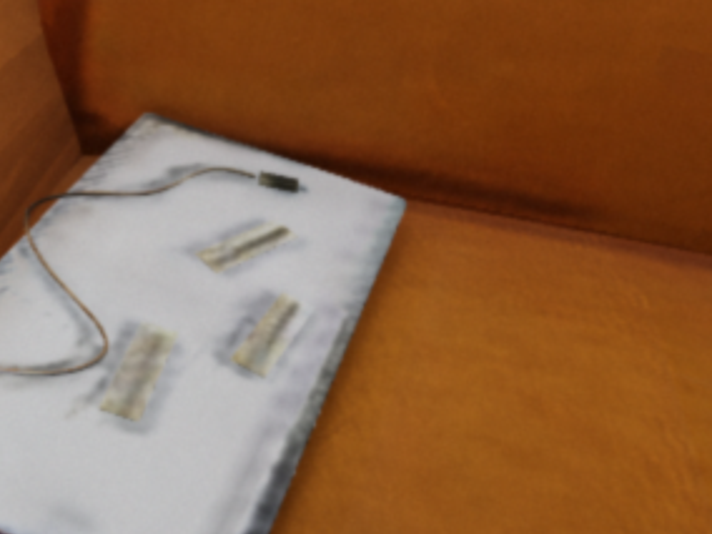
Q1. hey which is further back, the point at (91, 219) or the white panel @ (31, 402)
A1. The point at (91, 219)

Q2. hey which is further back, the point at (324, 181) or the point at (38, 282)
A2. The point at (324, 181)

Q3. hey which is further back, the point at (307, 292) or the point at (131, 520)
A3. The point at (307, 292)

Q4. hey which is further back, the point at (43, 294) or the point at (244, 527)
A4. The point at (43, 294)

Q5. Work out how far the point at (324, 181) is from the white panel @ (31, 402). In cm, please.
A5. 24.3 cm

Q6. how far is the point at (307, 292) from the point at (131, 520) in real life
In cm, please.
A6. 16.6 cm

